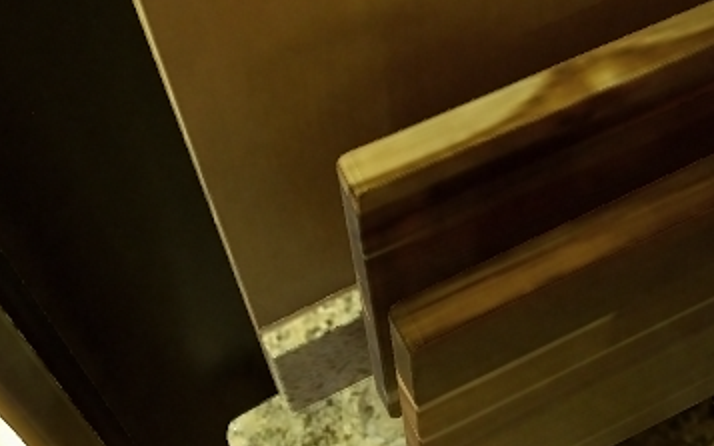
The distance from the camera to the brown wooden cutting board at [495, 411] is 63.4 cm.
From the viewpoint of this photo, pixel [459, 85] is 65.7 cm away.
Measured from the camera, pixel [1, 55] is 51.0 cm away.
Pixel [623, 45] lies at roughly 59.1 cm from the camera.
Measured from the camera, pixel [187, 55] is 53.6 cm away.
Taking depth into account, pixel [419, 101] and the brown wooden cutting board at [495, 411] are 17.2 cm apart.
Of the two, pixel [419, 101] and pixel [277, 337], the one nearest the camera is pixel [419, 101].
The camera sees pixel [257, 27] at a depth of 54.2 cm.
